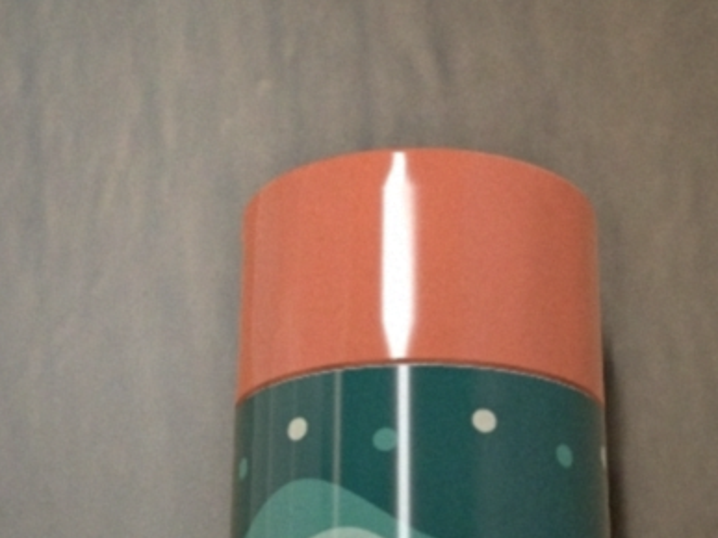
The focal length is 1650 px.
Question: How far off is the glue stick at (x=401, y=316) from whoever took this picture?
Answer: Roughly 0.109 meters.

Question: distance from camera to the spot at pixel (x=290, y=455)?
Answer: Roughly 0.109 meters.

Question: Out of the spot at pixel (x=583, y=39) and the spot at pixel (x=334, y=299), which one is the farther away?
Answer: The spot at pixel (x=583, y=39).

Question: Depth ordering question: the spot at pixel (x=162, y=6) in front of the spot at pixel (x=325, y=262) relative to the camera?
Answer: No.

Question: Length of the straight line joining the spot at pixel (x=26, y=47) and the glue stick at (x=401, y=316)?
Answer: Roughly 0.055 meters.

